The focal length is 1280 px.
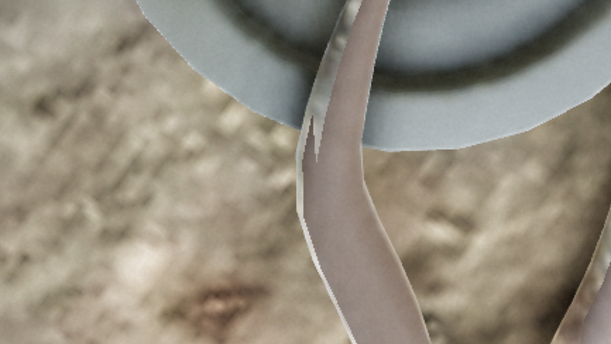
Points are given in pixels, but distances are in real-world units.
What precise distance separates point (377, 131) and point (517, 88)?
28mm

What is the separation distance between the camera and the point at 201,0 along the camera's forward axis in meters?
0.24

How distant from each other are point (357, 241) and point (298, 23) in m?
0.04

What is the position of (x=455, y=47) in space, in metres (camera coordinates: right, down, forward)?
(0.030, -0.025, 0.252)

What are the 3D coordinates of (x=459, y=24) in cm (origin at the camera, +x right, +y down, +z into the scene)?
(3.0, -2.9, 25.1)

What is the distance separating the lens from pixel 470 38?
0.25 m

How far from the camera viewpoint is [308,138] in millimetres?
238

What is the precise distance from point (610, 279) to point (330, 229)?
0.246 feet

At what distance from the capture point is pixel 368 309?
257mm

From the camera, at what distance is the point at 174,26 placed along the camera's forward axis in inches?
9.62

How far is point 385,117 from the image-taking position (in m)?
0.25

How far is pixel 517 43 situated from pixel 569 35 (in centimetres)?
1.1

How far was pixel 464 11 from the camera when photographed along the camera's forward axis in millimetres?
250

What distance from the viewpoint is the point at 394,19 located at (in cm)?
25.1
